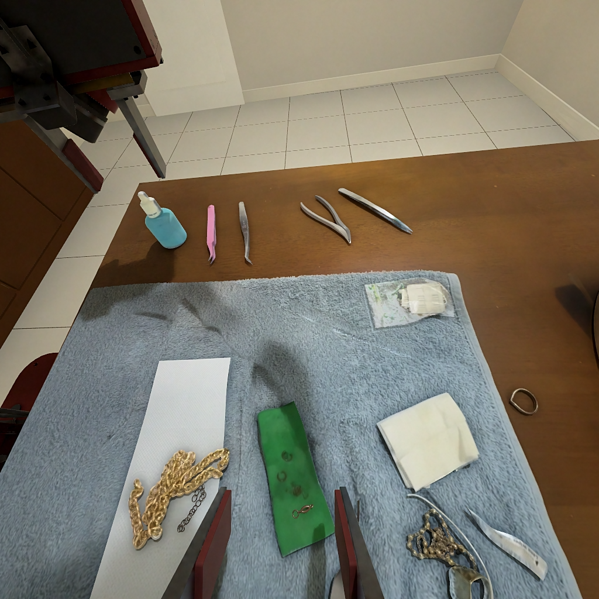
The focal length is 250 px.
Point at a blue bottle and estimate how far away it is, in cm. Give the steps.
Position in the image: (167, 237)
Edges: (158, 217), (177, 246)
Apparent span = √((177 − 158)² + (246 − 217)²) = 35 px
Actual span ≈ 4.2 cm
Depth = focal length × actual span ÷ apparent span = 250 × 4.2 ÷ 35 = 30.0 cm
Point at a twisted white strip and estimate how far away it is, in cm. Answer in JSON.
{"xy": [530, 561], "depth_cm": 15.1}
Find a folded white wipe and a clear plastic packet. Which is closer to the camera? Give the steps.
Folded white wipe: pixel (420, 447), depth ≈ 18.3 cm
Clear plastic packet: pixel (410, 292), depth ≈ 24.2 cm
Depths: 18.3 < 24.2
Answer: folded white wipe
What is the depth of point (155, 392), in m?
0.224
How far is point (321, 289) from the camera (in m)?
0.264
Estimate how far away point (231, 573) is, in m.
0.163
